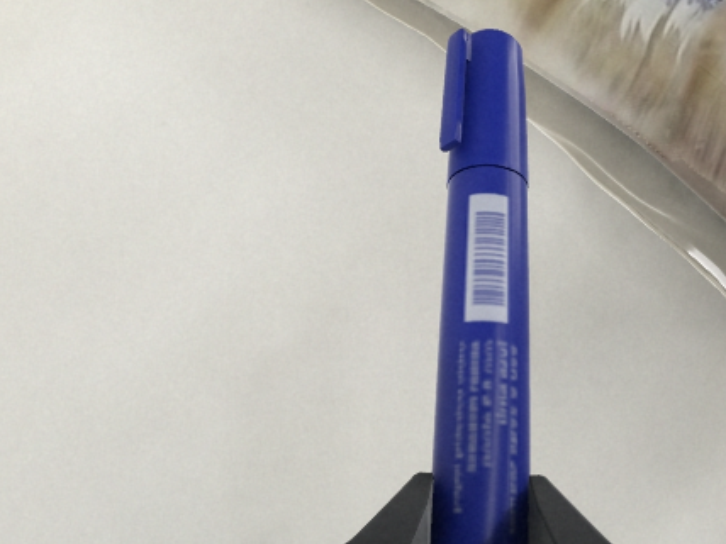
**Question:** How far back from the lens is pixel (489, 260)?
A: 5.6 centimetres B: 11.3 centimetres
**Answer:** B

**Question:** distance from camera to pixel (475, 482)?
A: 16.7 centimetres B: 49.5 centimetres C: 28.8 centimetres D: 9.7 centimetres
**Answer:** D

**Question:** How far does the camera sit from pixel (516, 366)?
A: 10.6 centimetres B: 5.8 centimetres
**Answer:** A

